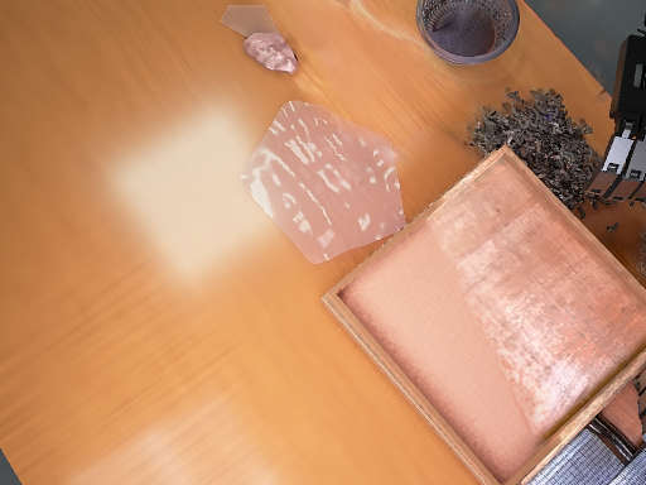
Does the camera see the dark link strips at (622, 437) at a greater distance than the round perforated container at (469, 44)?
no

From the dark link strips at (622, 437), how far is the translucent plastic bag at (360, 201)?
roughly 1.9 ft

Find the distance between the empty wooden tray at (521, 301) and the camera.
Estimated at 4.0 ft.

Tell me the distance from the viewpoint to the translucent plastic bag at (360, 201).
It's 4.3 ft away.

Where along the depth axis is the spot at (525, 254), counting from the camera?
4.1 ft.

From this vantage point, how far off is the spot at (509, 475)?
I'd estimate 3.8 ft.

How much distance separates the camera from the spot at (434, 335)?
Estimated at 4.0 ft.

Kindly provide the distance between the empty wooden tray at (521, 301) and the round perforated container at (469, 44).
~1.6 ft

